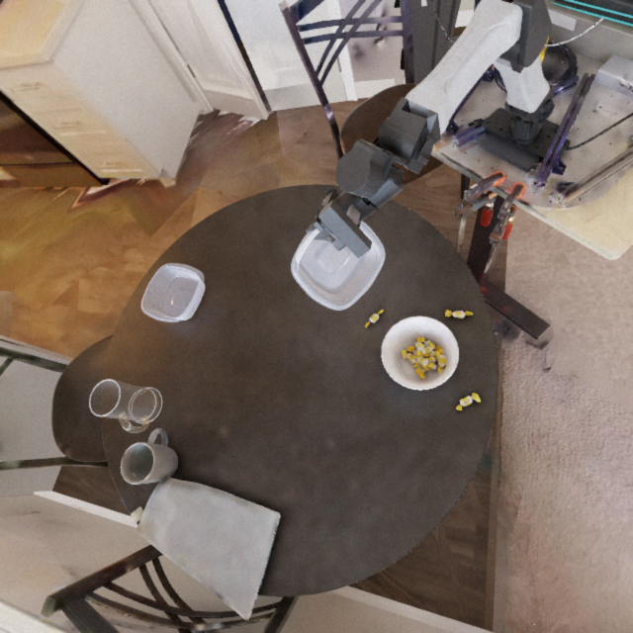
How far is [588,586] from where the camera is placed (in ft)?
4.053

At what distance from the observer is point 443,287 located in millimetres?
941

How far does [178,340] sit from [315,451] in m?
0.501

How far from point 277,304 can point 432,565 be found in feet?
3.610

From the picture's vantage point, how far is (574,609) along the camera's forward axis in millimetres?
1224

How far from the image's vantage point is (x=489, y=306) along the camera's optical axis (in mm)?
1634

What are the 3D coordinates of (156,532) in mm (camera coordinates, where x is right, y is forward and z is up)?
(-368, 883, -498)

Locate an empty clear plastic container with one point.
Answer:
[172, 301]

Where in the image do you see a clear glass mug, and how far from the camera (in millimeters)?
(132, 399), 930 millimeters

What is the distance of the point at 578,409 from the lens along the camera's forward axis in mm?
1416

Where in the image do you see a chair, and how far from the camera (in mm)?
(73, 606), 791 mm

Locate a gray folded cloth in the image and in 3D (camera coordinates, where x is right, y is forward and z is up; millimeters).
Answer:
[172,522], at (-330, 878, -472)

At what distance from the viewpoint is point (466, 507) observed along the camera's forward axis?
55.00 inches

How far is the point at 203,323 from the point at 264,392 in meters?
0.281

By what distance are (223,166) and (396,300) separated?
1.815 m

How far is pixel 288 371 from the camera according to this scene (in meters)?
0.969

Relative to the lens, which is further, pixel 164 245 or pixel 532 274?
pixel 164 245

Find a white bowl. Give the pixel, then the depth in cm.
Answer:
(405, 336), 89.8 cm

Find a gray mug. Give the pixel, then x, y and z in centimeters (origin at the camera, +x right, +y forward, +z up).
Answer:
(158, 457), at (-36.0, 87.6, -32.2)

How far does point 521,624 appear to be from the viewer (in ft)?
4.082

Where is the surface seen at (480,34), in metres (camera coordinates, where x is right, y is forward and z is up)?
(0.231, 0.540, 0.398)

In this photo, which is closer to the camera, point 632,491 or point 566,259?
point 632,491
